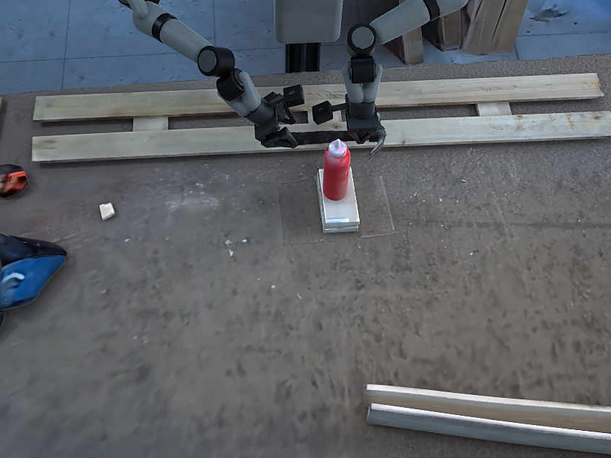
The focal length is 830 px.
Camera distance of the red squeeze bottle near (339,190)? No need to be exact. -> Approximately 1.8 m.
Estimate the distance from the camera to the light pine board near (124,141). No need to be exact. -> Roughly 2.0 m.
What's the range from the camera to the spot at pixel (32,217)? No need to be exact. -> About 1.9 m from the camera.
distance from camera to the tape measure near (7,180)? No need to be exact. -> I'd estimate 1.9 m.
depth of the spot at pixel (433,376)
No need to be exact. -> Somewhere near 1.7 m.
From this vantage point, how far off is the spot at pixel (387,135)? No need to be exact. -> Close to 2.0 m.
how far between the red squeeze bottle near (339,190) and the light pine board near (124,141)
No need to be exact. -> Straight line: 0.5 m.
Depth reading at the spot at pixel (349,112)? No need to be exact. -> I'd say 1.8 m.
